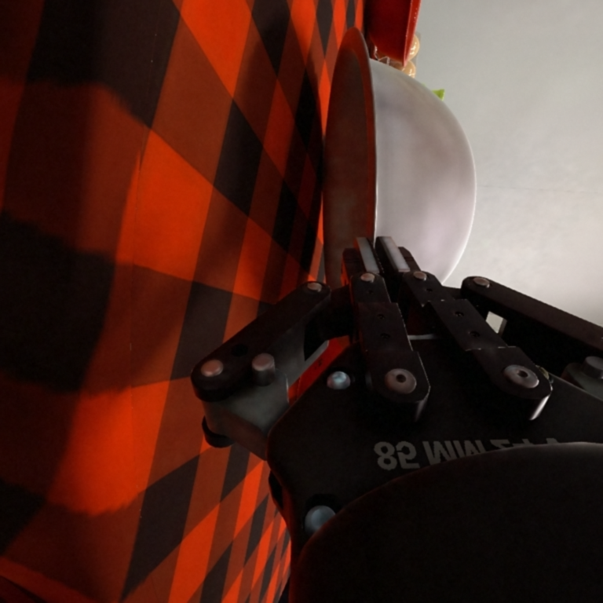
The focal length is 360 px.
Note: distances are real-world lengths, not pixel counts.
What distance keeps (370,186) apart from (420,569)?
5.64 inches

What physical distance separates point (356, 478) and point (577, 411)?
0.175ft

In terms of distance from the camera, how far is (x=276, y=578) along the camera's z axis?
41.0 centimetres

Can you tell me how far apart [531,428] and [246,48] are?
0.178 m

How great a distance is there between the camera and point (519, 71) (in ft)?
4.203

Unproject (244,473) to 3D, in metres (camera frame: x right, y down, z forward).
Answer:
(-0.039, 0.116, 0.242)

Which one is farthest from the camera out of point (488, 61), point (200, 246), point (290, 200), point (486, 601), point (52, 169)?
point (488, 61)

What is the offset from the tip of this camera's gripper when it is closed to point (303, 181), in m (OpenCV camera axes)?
(-0.031, -0.071, 0.104)

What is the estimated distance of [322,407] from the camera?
8.2cm

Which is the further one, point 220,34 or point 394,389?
point 220,34

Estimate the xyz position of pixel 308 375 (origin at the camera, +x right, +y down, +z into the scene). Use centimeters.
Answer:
(0.7, 7.4, 35.4)

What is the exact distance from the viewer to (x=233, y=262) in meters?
0.177

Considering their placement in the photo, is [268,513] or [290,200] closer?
[290,200]

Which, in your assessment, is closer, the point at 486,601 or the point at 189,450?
the point at 486,601

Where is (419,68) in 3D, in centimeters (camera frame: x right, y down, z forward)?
(44.8, -88.3, 135.3)

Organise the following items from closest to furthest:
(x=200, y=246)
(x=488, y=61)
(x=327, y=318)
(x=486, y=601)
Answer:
(x=486, y=601), (x=327, y=318), (x=200, y=246), (x=488, y=61)

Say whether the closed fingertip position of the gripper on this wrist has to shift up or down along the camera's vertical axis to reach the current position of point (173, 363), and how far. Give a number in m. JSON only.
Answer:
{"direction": "down", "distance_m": 0.046}

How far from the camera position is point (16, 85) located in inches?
4.02

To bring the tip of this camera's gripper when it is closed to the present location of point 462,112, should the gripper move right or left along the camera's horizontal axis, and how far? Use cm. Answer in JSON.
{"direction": "right", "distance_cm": 62.7}

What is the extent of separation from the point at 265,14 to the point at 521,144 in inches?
68.70

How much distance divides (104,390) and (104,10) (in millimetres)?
101

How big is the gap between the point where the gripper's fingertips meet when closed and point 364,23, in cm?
41.7

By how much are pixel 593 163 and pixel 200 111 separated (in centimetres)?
196.9

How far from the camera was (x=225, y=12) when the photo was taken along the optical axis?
0.452 feet

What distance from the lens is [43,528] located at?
0.114 metres

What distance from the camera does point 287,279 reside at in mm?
275

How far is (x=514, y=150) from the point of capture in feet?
5.109
